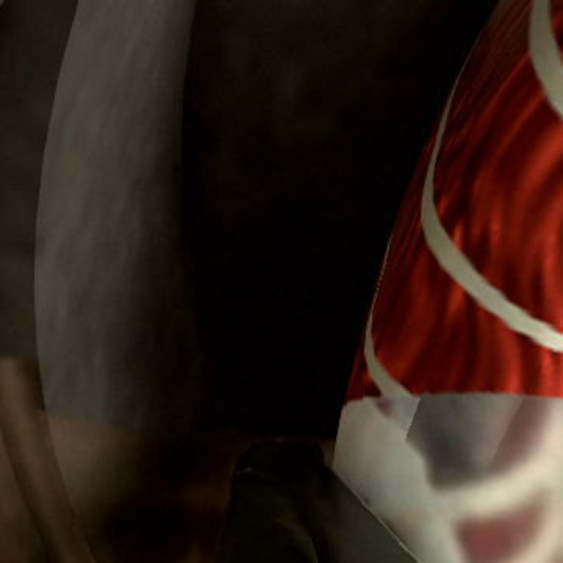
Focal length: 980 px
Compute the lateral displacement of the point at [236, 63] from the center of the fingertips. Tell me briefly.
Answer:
From here, 0.004 metres to the left.
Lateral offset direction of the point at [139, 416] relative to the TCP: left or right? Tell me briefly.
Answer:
The point at [139, 416]? left.
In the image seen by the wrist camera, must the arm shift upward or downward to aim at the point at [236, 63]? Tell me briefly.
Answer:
Camera frame says up.
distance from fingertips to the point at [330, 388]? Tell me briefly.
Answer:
About 0.027 metres straight-line.
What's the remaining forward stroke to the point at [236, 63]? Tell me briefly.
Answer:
I'd say 0.023 metres.
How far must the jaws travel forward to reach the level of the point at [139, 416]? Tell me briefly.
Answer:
Approximately 0.008 metres.
